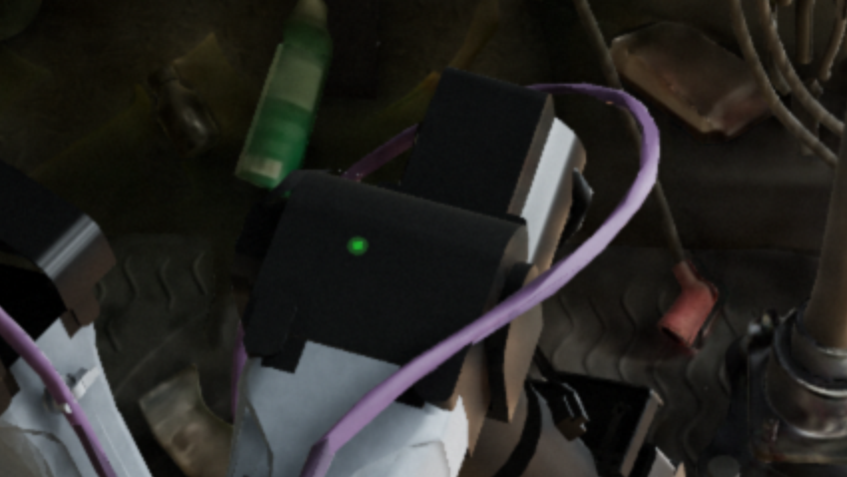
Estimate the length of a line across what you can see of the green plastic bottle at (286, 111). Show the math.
True size ≈ 10.8 cm
Endpoints: (262, 187), (323, 2)
Size in pixels = √((323 - 262)² + (187 - 2)²) = 195 px
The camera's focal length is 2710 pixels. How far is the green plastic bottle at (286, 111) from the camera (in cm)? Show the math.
Distance from the camera = focal length · true size / size in pixels = 2710 · 10.8 / 195 = 150.1 cm
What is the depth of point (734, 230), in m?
1.474
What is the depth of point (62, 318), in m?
1.016
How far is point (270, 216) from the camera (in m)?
0.805
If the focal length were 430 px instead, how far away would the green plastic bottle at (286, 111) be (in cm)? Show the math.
Distance from the camera = focal length · true size / size in pixels = 430 · 10.8 / 195 = 23.8 cm
